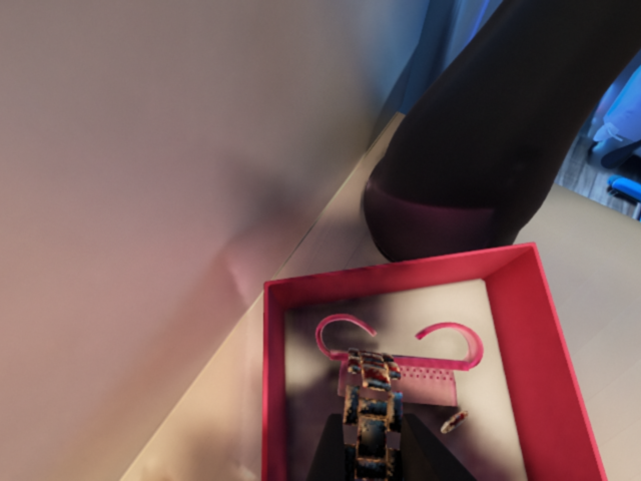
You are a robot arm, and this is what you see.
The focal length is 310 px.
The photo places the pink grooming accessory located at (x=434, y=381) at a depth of 5 in.
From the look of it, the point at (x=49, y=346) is 3 in from the camera.
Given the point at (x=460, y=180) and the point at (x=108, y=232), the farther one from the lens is the point at (x=460, y=180).
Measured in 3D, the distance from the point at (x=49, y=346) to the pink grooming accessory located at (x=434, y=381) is 5 in.
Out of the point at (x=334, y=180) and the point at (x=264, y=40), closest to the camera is the point at (x=264, y=40).
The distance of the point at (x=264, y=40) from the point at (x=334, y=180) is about 5 in.
